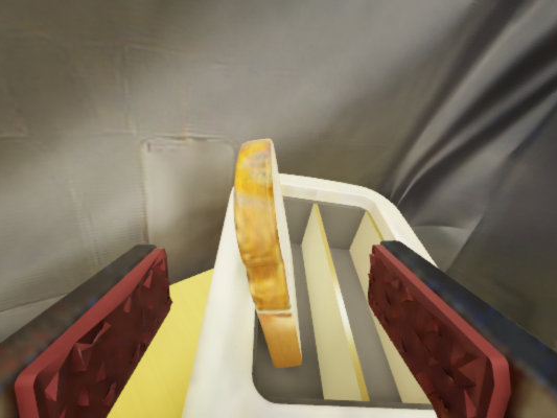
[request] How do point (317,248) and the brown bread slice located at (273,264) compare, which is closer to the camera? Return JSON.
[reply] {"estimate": "brown bread slice located at (273,264)"}
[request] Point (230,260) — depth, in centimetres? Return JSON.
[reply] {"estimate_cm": 13.6}
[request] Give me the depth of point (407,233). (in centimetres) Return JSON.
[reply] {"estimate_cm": 18.4}
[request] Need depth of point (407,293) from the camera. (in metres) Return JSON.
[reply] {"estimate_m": 0.051}
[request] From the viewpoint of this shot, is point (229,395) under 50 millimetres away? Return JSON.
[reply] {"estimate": false}
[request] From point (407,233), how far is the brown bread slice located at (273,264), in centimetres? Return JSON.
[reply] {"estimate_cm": 11.4}
